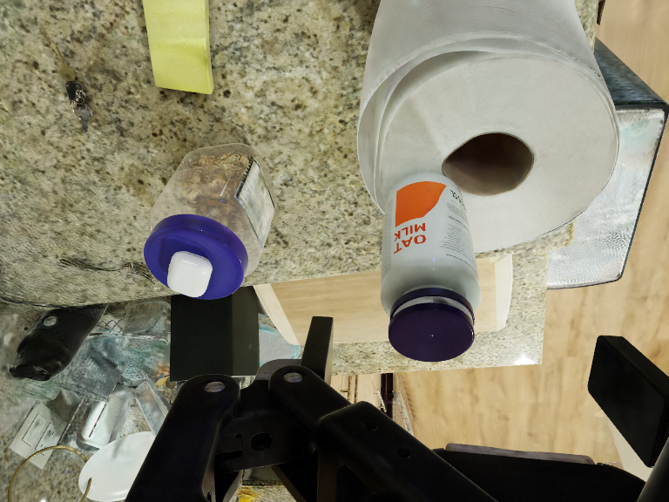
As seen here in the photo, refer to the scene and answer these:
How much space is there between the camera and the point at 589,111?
239 mm

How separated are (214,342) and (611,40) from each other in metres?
1.39

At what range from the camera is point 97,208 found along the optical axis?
0.69 metres

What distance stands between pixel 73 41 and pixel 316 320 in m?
0.54

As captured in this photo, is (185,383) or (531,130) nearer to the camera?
(185,383)

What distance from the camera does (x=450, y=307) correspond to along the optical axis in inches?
7.78

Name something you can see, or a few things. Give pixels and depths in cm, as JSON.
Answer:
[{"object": "clear tub", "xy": [210, 178], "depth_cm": 52.0}, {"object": "yellow green sponge", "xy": [188, 48], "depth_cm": 49.2}, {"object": "white bottle", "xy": [429, 203], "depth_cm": 24.3}]

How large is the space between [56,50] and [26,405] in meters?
0.92

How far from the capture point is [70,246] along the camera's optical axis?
74.7 centimetres

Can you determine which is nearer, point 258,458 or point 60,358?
point 258,458

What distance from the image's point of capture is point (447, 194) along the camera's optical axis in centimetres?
25.3

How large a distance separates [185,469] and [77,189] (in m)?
0.69

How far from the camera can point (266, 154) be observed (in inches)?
23.48

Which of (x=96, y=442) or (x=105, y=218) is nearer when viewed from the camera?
(x=105, y=218)

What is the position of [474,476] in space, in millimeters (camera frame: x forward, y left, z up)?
(87, -26, -43)

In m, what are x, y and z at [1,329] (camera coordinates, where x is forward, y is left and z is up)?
(1.044, 0.774, -0.181)

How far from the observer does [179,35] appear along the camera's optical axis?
1.589ft

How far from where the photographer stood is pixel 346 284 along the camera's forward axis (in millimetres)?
885
